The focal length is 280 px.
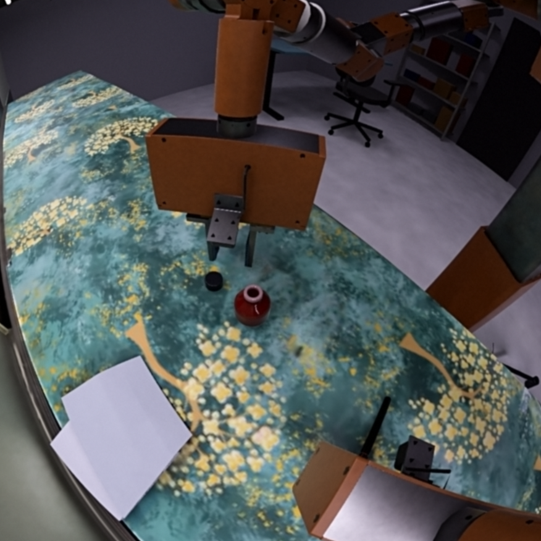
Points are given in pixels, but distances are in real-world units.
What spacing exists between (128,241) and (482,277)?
0.63m

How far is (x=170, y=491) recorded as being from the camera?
22.5 cm

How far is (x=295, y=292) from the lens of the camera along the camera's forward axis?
39.0cm

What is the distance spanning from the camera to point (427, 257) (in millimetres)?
1601

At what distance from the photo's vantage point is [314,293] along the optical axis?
1.286 feet

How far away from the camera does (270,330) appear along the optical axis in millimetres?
352

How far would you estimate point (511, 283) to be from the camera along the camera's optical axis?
13.95 inches

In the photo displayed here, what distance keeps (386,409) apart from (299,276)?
8.63 inches

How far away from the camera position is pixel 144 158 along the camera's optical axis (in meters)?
0.56

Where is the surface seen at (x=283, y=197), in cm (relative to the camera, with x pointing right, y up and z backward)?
(1.2, 6.7, -24.9)

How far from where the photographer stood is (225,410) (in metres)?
0.29

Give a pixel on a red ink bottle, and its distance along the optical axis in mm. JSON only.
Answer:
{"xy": [249, 314], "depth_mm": 329}

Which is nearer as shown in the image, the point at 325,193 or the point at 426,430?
the point at 426,430

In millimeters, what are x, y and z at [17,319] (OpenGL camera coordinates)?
(-401, -72, -311)

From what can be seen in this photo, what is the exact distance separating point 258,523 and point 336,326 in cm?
26.8

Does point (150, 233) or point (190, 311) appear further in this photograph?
point (150, 233)

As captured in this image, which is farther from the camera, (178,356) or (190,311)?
(190,311)

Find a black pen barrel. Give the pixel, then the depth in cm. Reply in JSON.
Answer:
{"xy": [372, 435], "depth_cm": 27.0}

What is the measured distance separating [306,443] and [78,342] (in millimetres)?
320
